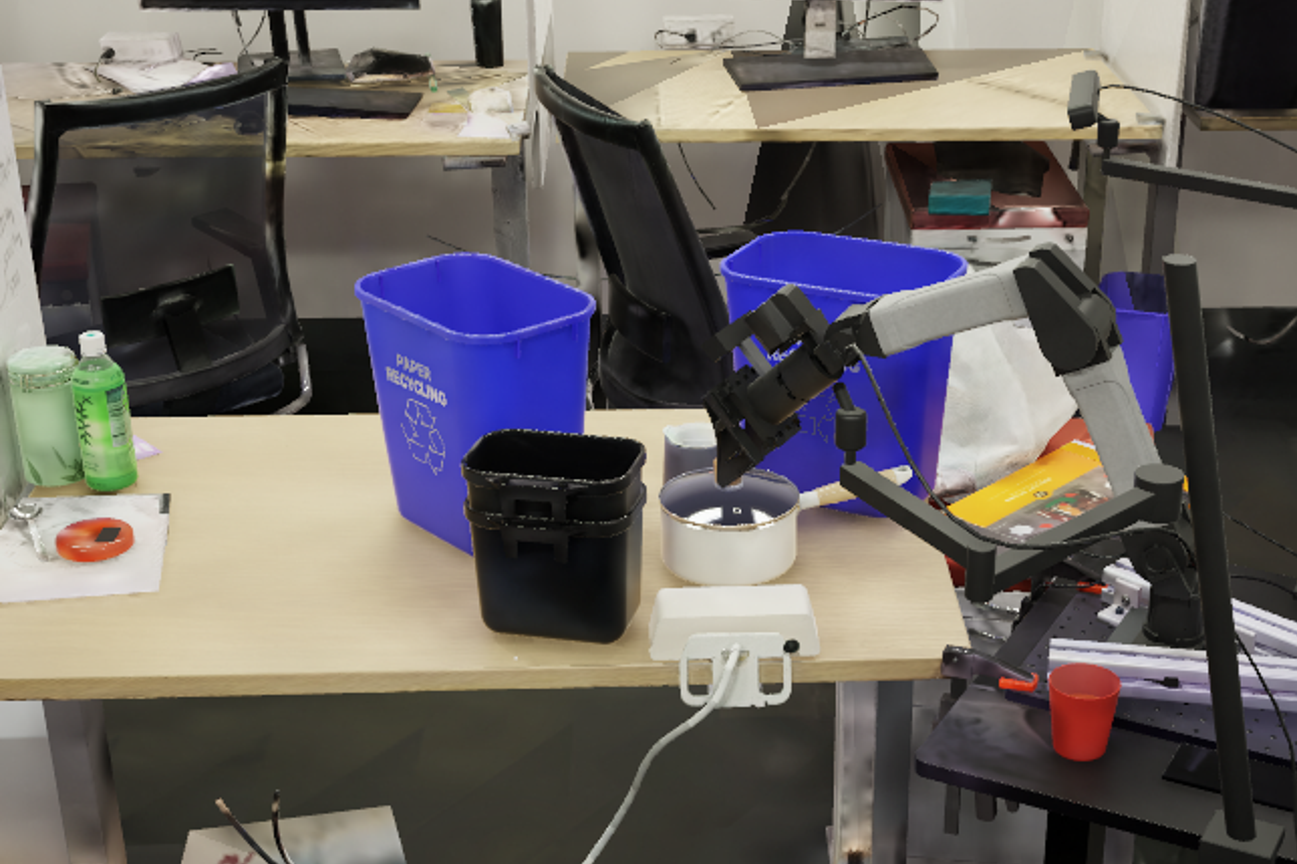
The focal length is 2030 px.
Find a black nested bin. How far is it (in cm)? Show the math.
Location: (548, 490)
Opposite edges: (461, 468), (642, 483)
Span in pixels = √((642 − 461)² + (483 − 468)²) = 182 px
Physical span ≈ 19.8 cm
Depth = focal length × physical span / span in pixels = 2030 × 19.8 / 182 = 220.8 cm
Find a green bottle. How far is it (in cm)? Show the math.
Location: (109, 452)
Opposite edges: (90, 332), (113, 491)
Span in pixels = √((113 − 90)² + (491 − 332)²) = 161 px
Physical span ≈ 21.0 cm
Depth = focal length × physical span / span in pixels = 2030 × 21.0 / 161 = 264.8 cm
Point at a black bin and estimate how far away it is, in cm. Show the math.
Location: (552, 603)
Opposite edges: (475, 574), (642, 562)
Span in pixels = √((642 − 475)² + (574 − 562)²) = 167 px
Physical span ≈ 18.6 cm
Depth = focal length × physical span / span in pixels = 2030 × 18.6 / 167 = 226.1 cm
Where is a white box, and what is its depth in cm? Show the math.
Location: (679, 625)
Opposite edges: (650, 650), (819, 643)
Span in pixels = √((819 − 650)² + (650 − 643)²) = 169 px
Physical span ≈ 18.7 cm
Depth = focal length × physical span / span in pixels = 2030 × 18.7 / 169 = 224.6 cm
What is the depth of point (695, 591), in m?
2.281
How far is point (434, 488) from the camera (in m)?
2.474
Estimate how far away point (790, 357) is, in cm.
230.6
